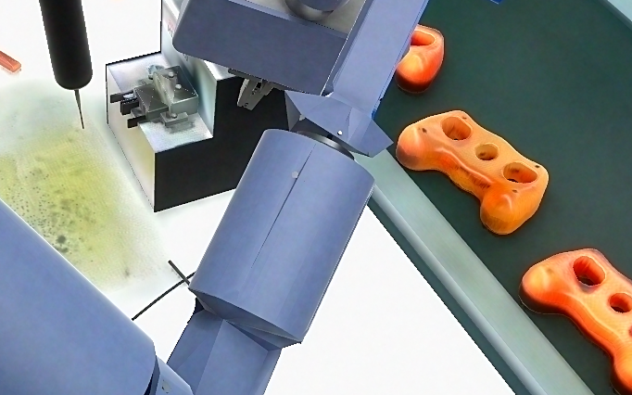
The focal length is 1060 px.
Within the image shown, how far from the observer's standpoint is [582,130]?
3.625ft

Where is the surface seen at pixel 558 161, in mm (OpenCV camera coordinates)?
(241, -36, 1069)

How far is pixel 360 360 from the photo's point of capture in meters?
0.880

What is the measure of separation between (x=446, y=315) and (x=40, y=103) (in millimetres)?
444

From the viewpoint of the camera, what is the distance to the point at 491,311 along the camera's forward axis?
92.9 cm

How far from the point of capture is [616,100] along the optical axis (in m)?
1.143

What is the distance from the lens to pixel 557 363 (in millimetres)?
901

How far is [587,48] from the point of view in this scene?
119.8 centimetres

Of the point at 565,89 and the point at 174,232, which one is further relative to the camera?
the point at 565,89

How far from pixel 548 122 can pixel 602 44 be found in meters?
0.161

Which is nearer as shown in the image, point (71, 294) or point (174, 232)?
point (71, 294)

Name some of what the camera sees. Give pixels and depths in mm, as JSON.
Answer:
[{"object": "orange controller shell", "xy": [495, 159], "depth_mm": 1021}]

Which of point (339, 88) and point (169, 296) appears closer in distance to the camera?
point (339, 88)

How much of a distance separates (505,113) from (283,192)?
631 millimetres

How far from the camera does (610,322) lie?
90.6 cm

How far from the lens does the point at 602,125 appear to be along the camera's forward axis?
1114 millimetres

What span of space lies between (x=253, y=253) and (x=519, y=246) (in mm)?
522

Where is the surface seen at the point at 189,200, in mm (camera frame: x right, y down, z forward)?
(-116, 3, 969)
